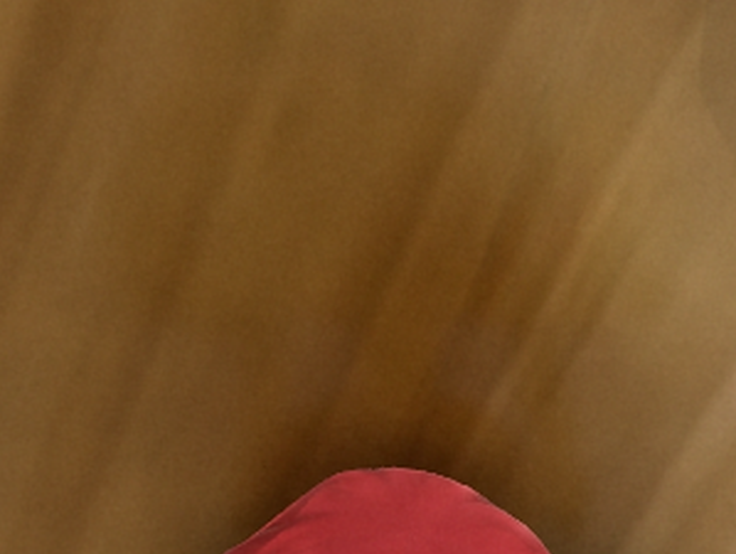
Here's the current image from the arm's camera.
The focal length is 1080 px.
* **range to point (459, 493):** 0.166 m
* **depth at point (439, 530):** 0.155 m
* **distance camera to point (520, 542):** 0.158 m
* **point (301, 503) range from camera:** 0.169 m
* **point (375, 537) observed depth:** 0.153 m
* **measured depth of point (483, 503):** 0.166 m
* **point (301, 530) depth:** 0.158 m
